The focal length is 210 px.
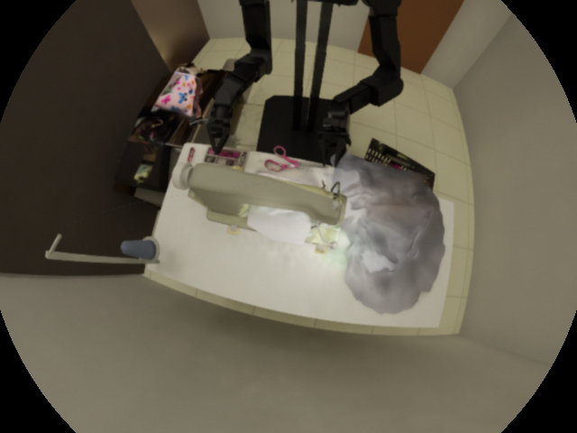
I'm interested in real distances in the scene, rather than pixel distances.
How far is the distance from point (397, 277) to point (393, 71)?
2.465 feet

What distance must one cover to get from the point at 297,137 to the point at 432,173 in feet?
3.420

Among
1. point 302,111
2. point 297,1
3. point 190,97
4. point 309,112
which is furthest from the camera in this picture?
point 302,111

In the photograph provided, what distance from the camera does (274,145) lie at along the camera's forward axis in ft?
4.397

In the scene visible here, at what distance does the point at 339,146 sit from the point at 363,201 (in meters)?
0.223

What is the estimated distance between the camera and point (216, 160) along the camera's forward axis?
0.767 metres

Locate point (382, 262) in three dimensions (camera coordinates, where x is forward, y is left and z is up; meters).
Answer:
(0.652, -0.321, -0.155)

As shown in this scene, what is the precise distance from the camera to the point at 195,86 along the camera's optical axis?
0.880m

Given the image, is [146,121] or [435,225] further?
[146,121]

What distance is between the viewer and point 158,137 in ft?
2.980

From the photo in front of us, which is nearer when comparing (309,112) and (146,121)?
(146,121)

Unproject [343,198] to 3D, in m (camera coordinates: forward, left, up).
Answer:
(0.502, -0.137, 0.046)

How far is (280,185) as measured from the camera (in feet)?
1.665

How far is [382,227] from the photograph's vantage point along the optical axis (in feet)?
2.214

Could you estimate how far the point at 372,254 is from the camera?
2.162 feet

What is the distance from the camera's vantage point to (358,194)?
70.3cm

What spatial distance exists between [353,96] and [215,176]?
518 mm
